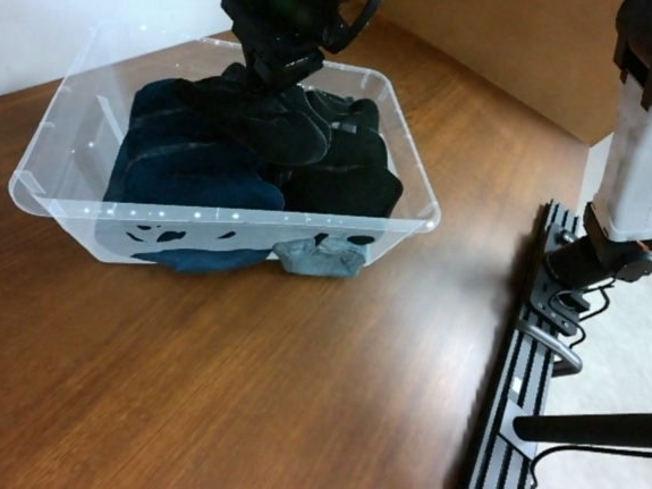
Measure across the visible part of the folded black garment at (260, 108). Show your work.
Real size ≈ 13.8 cm
Endpoints: (213, 76), (325, 153)
Apparent size = √((325 - 213)² + (153 - 76)²) = 136 px
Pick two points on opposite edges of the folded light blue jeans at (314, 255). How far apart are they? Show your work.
Real size ≈ 11.2 cm
Endpoints: (273, 252), (367, 259)
Apparent size = √((367 - 273)² + (259 - 252)²) = 94 px
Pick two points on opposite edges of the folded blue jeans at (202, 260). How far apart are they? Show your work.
Real size ≈ 13.0 cm
Endpoints: (142, 260), (262, 260)
Apparent size = 262 - 142 = 120 px
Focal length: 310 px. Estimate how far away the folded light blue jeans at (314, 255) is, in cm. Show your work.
Depth = focal length × real size / apparent size = 310 × 11.2 / 94 = 36.9 cm
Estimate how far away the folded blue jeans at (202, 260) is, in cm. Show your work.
Depth = focal length × real size / apparent size = 310 × 13.0 / 120 = 33.6 cm
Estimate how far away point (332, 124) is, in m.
0.406
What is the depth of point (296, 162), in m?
0.289
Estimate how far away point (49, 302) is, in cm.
31.7
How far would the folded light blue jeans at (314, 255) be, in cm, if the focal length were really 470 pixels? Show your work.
Depth = focal length × real size / apparent size = 470 × 11.2 / 94 = 56.0 cm
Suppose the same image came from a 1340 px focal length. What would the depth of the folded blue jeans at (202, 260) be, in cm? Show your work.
Depth = focal length × real size / apparent size = 1340 × 13.0 / 120 = 145.2 cm
